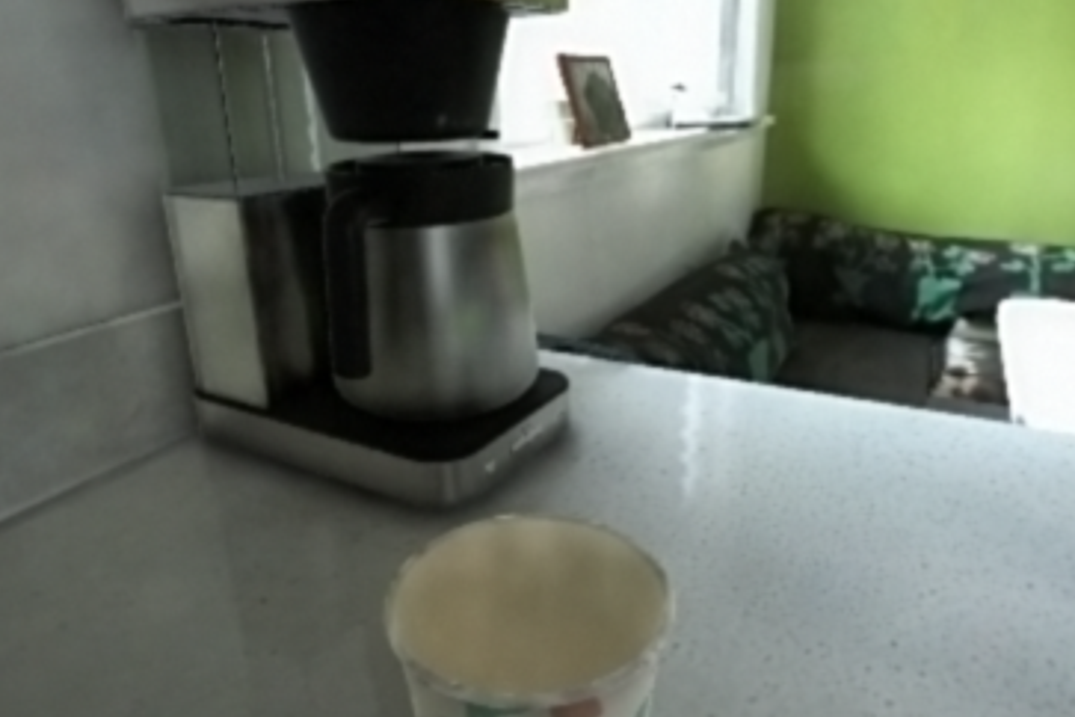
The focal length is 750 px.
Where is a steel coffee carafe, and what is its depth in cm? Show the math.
Location: (439, 333)
Opposite edges: (421, 172), (439, 420)
Size in the image = √((439 − 421)² + (420 − 172)²) = 249 px
Real size ≈ 16.4 cm
Depth = focal length × real size ÷ size in the image = 750 × 16.4 ÷ 249 = 49.4 cm
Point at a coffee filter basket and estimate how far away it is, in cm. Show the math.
Location: (424, 54)
Opposite edges: (308, 74), (499, 74)
Size in the image = 499 − 308 = 191 px
Real size ≈ 11.9 cm
Depth = focal length × real size ÷ size in the image = 750 × 11.9 ÷ 191 = 46.7 cm
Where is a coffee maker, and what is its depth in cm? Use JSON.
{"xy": [238, 173], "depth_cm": 49.5}
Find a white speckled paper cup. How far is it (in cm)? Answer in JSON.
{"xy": [534, 688], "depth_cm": 28.7}
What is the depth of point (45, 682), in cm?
35.0
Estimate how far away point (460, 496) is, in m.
0.482
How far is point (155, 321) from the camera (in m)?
0.562
